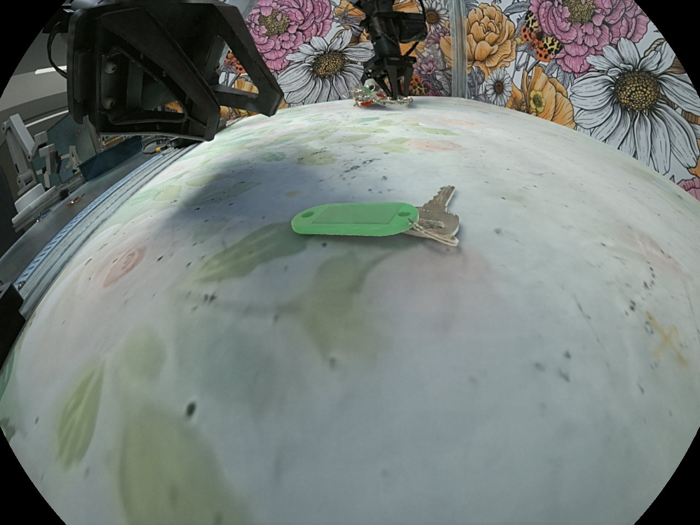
With the surface at x=551, y=238 as zero, what's the depth of the silver metal key holder at x=367, y=98? (Unit: cm) Leave out the unit.
31.8
Tell me the distance between the surface at x=485, y=10 and the silver metal key holder at x=367, y=98. (Unit: cm) Leave out the unit.
60.3
In terms of distance from the camera, does the dark blue tub at x=118, y=153 exceed the surface at x=440, y=136?
Yes
Check the photo: how much farther is the surface at x=485, y=10 than the surface at x=612, y=216? (Unit: cm) Leave out the unit.
36.9
